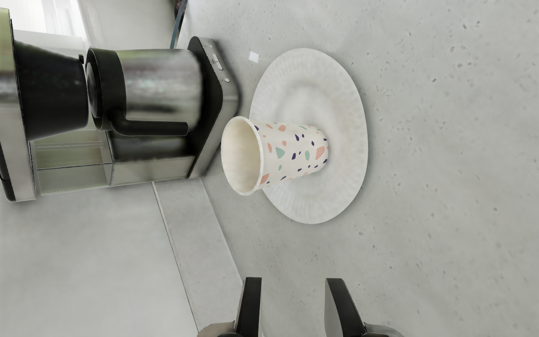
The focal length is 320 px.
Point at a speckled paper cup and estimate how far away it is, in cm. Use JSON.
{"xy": [283, 152], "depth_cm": 34.1}
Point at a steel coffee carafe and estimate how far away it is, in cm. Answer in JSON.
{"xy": [162, 81], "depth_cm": 51.5}
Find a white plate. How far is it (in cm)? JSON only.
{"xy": [308, 80], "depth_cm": 40.1}
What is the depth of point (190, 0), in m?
0.672
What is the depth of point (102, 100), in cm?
47.3
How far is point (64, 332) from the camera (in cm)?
47.3
